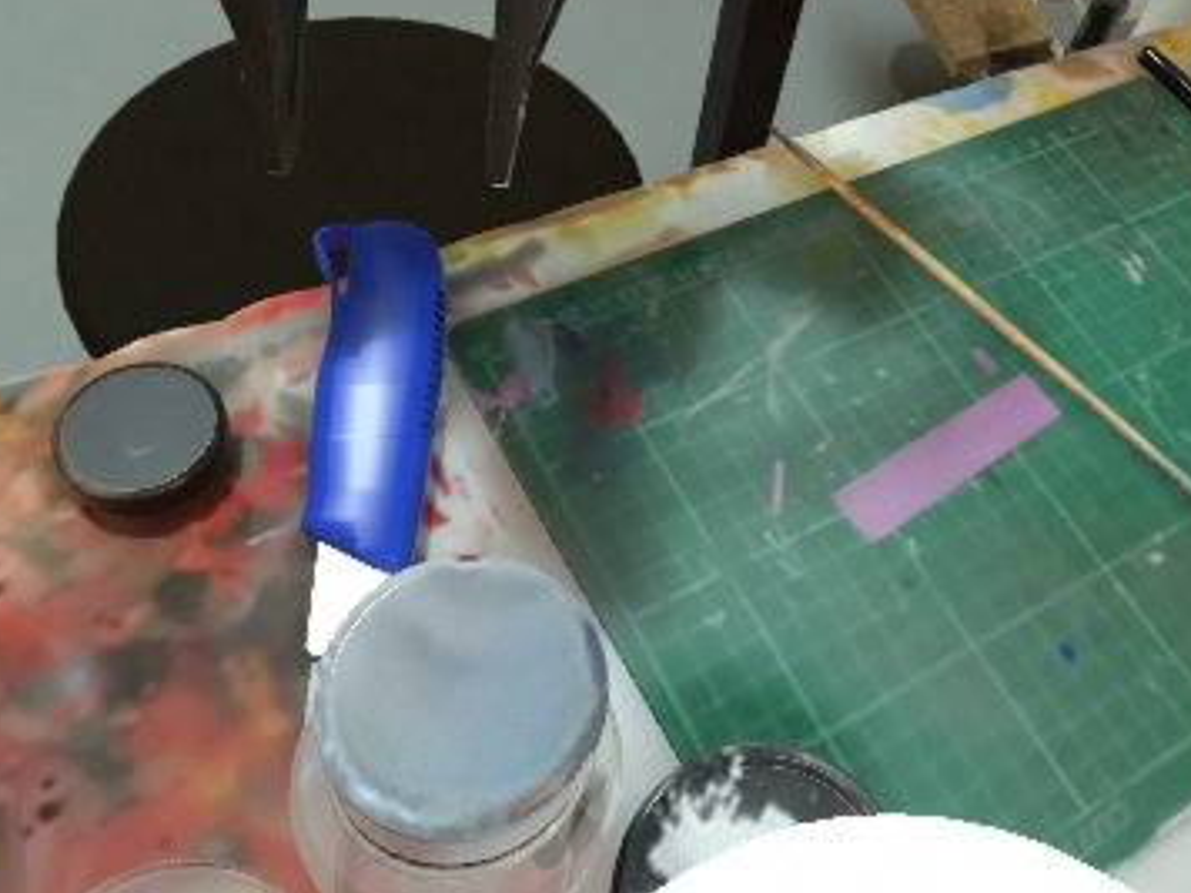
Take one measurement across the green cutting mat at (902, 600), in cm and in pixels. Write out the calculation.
Physical size ≈ 23.0 cm
Edge pixels: (546, 291), (1166, 829)
Size in pixels = sqrt((1166 - 546)^2 + (829 - 291)^2) = 821 px
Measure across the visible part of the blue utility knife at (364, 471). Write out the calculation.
Physical size ≈ 3.1 cm
Edge pixels: (307, 469), (428, 474)
Size in pixels = sqrt((428 - 307)^2 + (474 - 469)^2) = 121 px
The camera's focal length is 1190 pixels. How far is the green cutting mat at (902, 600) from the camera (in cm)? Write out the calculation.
Depth = focal length * physical size / size in pixels = 1190 * 23.0 / 821 = 33.3 cm
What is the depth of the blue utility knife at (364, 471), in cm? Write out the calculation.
Depth = focal length * physical size / size in pixels = 1190 * 3.1 / 121 = 30.5 cm
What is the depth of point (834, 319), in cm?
38.2
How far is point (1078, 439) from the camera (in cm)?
37.1
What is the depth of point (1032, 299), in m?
0.400
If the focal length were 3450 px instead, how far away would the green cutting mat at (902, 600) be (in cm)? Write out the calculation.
Depth = focal length * physical size / size in pixels = 3450 * 23.0 / 821 = 96.7 cm
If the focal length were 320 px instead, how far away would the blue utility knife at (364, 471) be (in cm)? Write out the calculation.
Depth = focal length * physical size / size in pixels = 320 * 3.1 / 121 = 8.2 cm
